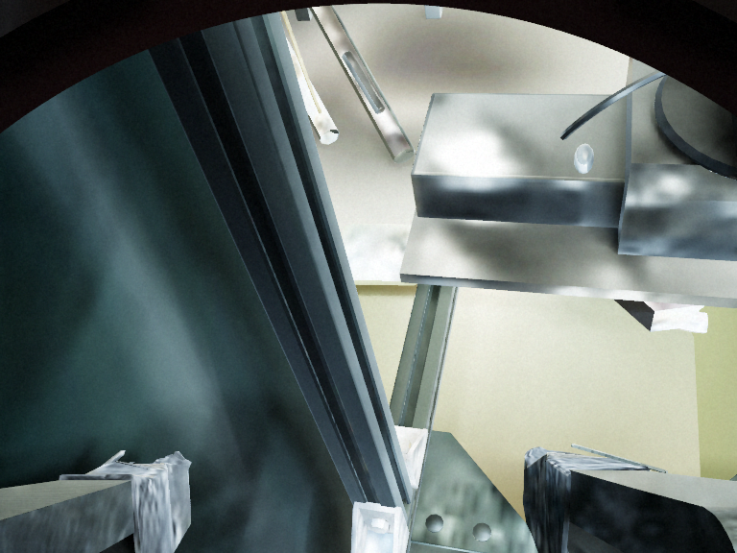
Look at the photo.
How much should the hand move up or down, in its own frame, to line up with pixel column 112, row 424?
0.007 m up
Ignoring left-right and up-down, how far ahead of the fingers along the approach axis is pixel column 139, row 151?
0.042 m
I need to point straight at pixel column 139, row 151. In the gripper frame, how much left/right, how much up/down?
0.054 m left, 0.063 m up
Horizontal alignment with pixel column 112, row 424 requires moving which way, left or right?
Left
